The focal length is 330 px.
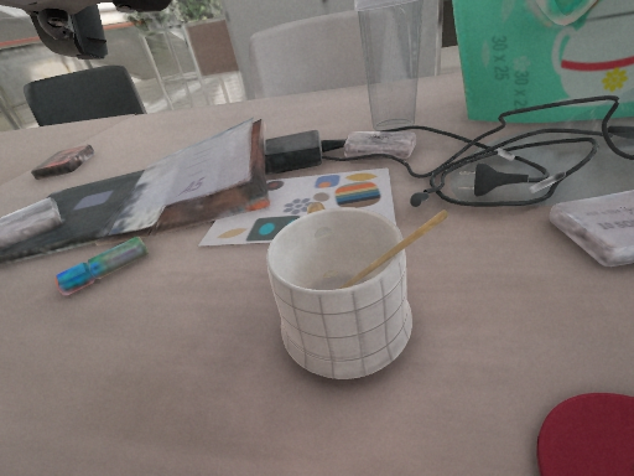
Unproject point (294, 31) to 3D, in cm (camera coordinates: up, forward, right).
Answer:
(55.0, 88.6, -6.1)

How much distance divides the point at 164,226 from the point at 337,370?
0.292 meters

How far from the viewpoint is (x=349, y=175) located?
42.4cm

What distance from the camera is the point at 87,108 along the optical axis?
1395mm

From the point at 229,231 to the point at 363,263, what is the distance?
17.9cm

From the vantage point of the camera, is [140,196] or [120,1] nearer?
[120,1]

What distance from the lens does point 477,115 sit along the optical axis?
0.502m

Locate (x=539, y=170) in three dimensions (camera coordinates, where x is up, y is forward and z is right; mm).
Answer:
(72, 354, 237)

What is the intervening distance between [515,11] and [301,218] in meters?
0.418

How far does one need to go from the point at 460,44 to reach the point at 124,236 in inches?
20.44

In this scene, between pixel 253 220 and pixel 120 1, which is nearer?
pixel 120 1

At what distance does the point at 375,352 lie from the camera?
190 mm

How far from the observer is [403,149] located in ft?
1.418

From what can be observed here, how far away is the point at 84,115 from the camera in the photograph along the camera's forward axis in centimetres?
140.5

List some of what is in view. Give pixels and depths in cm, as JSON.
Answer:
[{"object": "dark notebook", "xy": [86, 210], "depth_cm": 44.8}, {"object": "clear container", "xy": [389, 84], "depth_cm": 47.0}]

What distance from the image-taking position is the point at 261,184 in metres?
0.409

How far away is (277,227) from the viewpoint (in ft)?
1.165

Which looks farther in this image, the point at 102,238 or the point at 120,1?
the point at 102,238
